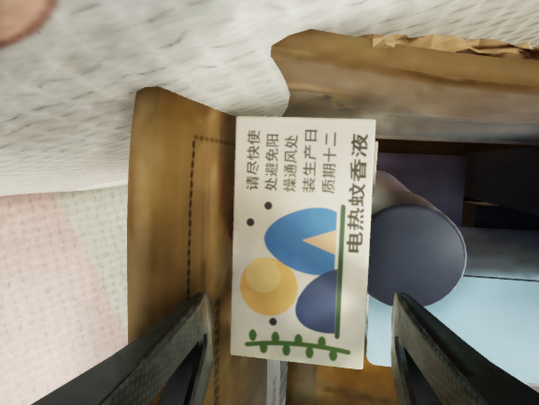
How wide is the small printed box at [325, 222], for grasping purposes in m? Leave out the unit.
0.046

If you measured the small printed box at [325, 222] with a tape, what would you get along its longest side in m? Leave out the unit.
0.083

